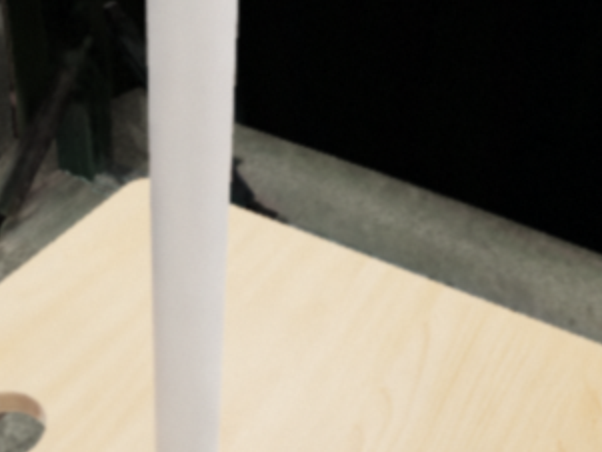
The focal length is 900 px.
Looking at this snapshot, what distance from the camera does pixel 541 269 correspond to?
1.618m

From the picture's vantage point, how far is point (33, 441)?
48.46 inches

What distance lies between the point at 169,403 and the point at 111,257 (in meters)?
0.383

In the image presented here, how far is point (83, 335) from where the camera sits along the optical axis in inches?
21.52

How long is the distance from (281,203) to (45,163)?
49.0 centimetres

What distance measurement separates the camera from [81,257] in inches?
23.86

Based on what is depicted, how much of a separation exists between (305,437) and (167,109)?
1.121 ft

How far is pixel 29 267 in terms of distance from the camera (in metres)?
0.594

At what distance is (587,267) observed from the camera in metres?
1.631

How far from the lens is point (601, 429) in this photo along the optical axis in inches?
20.52

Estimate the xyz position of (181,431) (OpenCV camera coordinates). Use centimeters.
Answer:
(-3.3, 5.5, 24.3)

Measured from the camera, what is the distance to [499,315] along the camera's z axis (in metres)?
0.590

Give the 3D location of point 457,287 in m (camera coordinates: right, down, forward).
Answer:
(0.252, 0.099, 1.533)

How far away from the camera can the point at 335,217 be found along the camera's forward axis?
170.0cm

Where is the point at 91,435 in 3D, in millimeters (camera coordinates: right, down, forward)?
(-115, 114, 486)
